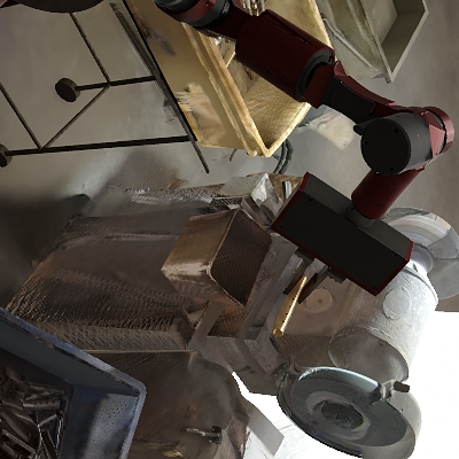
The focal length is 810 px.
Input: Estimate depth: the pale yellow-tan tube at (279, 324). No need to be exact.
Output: 3 ft
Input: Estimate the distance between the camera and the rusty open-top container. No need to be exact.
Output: 6 ft
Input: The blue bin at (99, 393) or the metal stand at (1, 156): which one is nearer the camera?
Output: the blue bin
